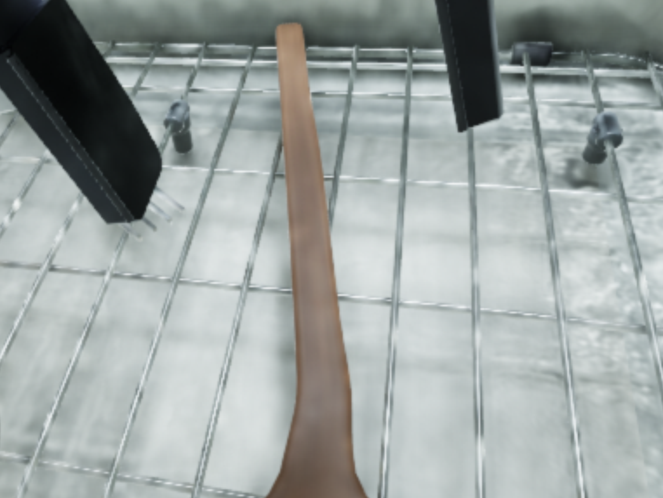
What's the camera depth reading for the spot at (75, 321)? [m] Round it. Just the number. 0.23
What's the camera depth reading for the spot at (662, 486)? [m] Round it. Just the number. 0.19
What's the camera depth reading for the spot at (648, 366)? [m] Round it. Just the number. 0.22
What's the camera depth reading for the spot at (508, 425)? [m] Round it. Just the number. 0.20
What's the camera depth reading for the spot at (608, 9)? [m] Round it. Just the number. 0.30
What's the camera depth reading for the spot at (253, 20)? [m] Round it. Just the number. 0.32
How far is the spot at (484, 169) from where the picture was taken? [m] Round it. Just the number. 0.28
